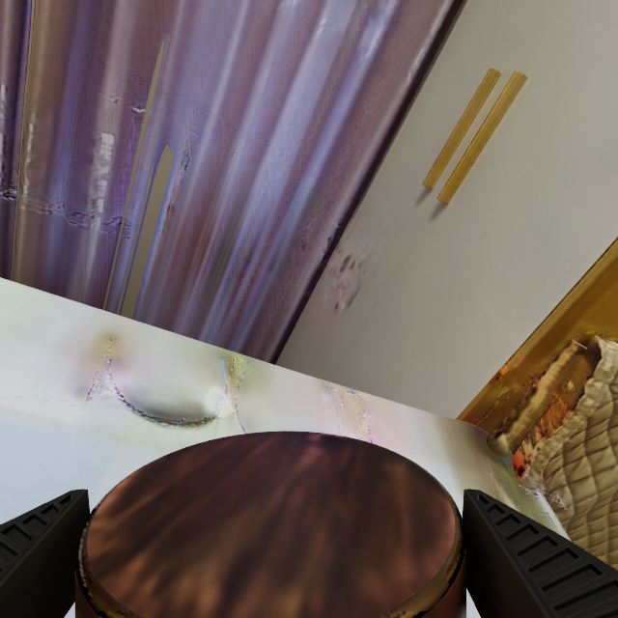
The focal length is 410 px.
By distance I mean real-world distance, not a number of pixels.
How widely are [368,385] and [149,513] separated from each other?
2.269 feet

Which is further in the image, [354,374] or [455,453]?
[354,374]

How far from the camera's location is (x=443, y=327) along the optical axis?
0.617 meters

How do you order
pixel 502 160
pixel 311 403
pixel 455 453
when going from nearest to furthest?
pixel 311 403
pixel 455 453
pixel 502 160

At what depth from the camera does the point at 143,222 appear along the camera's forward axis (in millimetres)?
1271

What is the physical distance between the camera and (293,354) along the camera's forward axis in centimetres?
128.9

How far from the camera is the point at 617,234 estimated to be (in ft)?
1.327

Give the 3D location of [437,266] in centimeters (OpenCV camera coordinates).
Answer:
(21.3, -6.9, 68.2)

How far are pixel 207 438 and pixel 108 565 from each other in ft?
0.844

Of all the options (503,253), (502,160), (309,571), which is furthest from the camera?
(502,160)

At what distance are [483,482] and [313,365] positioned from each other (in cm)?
67.2

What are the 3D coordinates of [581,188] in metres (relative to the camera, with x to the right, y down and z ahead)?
(0.304, -0.134, 0.461)

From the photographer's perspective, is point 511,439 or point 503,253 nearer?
point 511,439

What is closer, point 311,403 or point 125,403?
point 125,403

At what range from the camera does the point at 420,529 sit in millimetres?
103

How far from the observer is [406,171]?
0.917 meters

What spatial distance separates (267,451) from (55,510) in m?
0.066

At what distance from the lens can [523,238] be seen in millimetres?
520

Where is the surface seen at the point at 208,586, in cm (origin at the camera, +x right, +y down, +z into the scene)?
(-2.1, 5.7, 8.4)

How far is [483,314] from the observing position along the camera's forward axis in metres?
0.547

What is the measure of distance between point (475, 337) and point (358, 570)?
50.4cm

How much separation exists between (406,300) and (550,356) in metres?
0.297

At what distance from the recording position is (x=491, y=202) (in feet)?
1.980
